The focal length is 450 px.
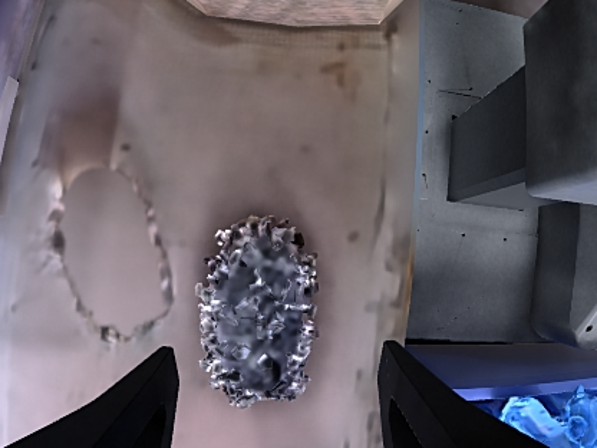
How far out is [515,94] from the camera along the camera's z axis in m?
0.406

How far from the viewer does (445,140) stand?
59.9 centimetres

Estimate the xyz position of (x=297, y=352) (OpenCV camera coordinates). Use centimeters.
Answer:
(0.0, 3.9, 13.4)

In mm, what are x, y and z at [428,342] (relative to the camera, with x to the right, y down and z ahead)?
(223, 208, 749)

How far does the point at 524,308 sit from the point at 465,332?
0.097m

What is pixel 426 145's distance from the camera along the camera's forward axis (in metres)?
0.594

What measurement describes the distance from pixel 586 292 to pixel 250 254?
1.651ft

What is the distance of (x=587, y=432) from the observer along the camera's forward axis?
1.321 ft

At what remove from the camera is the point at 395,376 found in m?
0.095

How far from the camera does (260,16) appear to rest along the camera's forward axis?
0.147 metres

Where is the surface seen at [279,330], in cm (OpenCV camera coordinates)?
(-0.5, 3.1, 12.9)

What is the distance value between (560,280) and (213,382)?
0.532 m

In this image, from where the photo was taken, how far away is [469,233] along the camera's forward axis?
1.939ft

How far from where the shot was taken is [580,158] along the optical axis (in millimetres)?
269

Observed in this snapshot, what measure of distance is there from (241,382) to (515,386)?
1.332ft

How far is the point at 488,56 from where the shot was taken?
0.605 m
